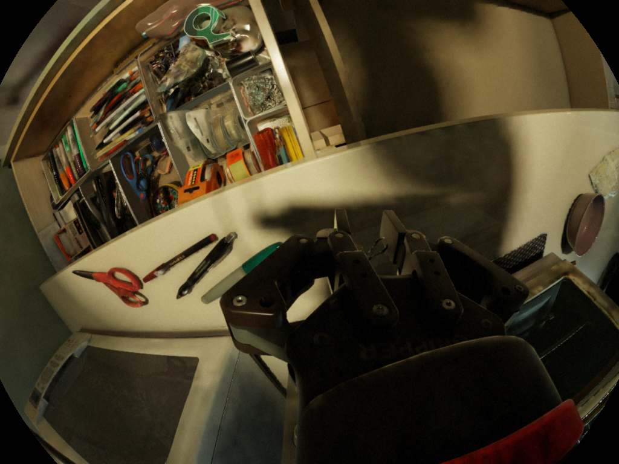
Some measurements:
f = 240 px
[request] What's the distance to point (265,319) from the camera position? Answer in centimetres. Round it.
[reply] The camera is 7cm from point (265,319).
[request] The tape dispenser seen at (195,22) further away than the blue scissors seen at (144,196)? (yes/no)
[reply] no
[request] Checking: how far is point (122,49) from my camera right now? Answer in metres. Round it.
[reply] The depth is 0.26m.
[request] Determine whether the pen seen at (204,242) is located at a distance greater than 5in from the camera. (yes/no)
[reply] yes
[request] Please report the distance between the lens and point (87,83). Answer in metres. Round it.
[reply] It's roughly 0.28m from the lens.
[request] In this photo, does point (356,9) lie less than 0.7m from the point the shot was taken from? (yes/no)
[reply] yes
